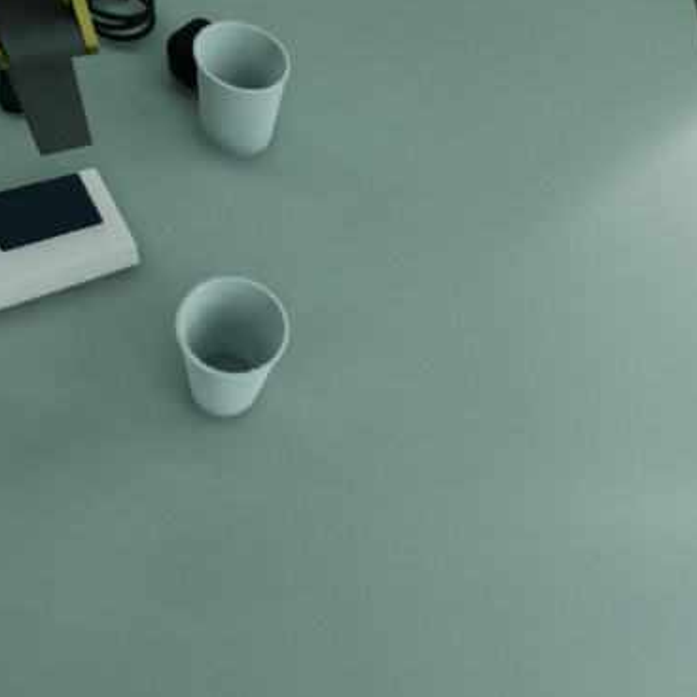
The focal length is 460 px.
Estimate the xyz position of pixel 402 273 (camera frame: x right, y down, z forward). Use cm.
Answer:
(4.1, -5.6, 38.7)

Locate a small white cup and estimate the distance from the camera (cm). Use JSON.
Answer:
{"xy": [233, 65], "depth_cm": 37.7}

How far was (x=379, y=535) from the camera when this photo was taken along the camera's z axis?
0.29m

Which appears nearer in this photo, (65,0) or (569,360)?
(65,0)

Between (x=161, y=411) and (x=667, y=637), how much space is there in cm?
38.9

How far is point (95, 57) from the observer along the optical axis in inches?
14.97

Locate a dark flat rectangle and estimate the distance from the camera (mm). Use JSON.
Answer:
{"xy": [76, 207], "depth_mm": 289}

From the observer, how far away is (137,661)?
22.4 cm

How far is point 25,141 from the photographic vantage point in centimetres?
33.0

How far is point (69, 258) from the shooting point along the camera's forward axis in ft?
0.92

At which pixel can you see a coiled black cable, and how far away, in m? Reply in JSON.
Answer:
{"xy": [150, 6], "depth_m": 0.392}

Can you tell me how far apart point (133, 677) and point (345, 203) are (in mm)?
363

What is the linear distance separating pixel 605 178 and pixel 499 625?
450 millimetres

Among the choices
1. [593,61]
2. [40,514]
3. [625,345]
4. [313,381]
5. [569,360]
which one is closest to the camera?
[40,514]

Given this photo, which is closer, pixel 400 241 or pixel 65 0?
pixel 65 0

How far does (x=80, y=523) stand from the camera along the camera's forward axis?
0.794 ft

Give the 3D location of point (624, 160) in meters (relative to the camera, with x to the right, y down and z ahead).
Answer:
(0.290, -0.194, 0.540)

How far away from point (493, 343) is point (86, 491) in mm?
316

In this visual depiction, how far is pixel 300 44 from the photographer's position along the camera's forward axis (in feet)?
1.51

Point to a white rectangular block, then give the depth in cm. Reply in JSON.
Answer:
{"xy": [57, 260], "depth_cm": 27.7}

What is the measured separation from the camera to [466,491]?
325 millimetres
